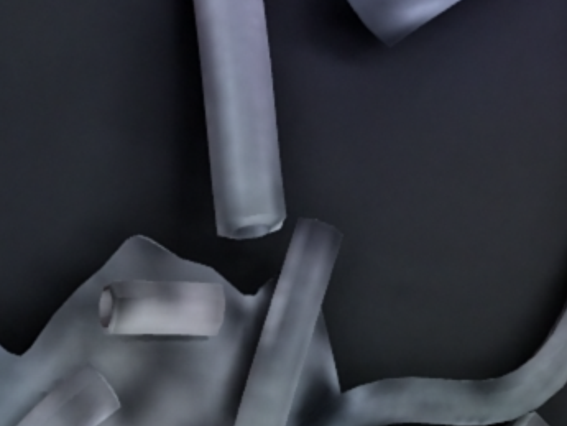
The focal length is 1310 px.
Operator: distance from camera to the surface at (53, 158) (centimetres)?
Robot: 16.9 centimetres or so.
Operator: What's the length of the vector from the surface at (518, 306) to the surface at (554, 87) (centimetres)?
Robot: Approximately 3.1 centimetres.
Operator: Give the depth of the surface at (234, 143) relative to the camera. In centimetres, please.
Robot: Somewhere near 16.0 centimetres.
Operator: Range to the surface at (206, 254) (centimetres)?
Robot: It's 17.1 centimetres away.
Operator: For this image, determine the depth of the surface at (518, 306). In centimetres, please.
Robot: I'd estimate 17.6 centimetres.
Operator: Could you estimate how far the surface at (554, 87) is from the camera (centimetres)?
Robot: Estimated at 18.2 centimetres.
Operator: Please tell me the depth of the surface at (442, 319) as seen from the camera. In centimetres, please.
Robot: 17.4 centimetres from the camera.
